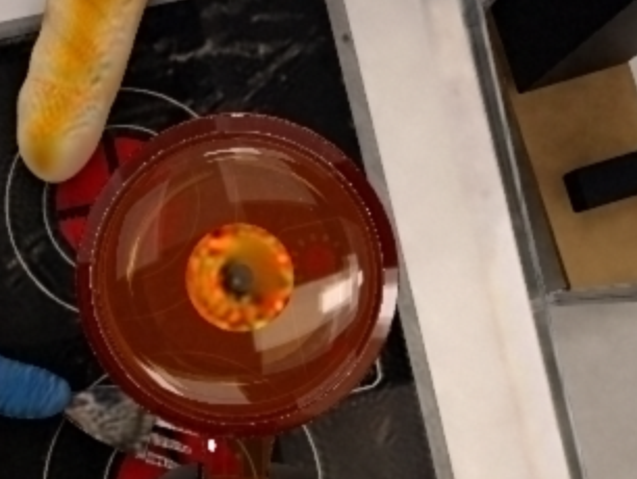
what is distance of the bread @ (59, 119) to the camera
19.7 centimetres
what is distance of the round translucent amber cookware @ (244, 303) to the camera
13.1 centimetres
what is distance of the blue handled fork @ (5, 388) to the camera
19.1 centimetres
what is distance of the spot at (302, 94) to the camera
23.3 centimetres
